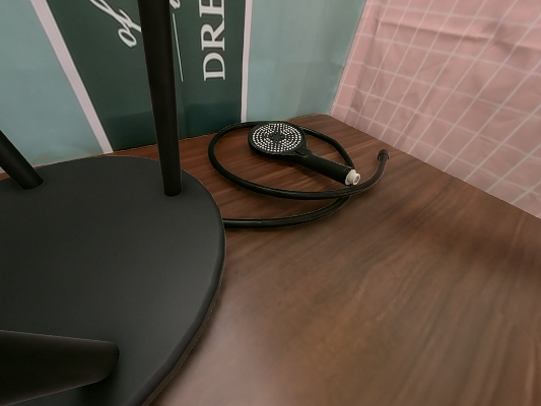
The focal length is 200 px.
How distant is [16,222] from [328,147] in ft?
1.779

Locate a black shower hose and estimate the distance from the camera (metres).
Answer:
[332,208], 0.326 metres

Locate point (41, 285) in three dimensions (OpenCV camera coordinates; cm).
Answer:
(-19.2, 6.9, 15.4)

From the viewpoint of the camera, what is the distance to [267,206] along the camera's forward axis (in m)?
0.326

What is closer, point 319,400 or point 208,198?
point 319,400

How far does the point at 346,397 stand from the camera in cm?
17.6

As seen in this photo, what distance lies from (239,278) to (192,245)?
0.231 feet

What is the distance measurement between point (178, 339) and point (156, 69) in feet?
0.693

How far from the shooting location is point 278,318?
0.209 meters

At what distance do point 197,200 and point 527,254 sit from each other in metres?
0.508

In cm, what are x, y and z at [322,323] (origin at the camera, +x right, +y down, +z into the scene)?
(5.3, 12.5, 21.4)

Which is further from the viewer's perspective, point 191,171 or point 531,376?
point 191,171

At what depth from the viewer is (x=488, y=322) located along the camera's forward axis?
25.1 centimetres

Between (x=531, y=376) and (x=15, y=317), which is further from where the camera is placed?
(x=531, y=376)

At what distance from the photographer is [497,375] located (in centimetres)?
21.2

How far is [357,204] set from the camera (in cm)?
36.8

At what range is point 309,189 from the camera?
377 millimetres

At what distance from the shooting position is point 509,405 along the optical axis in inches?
7.71
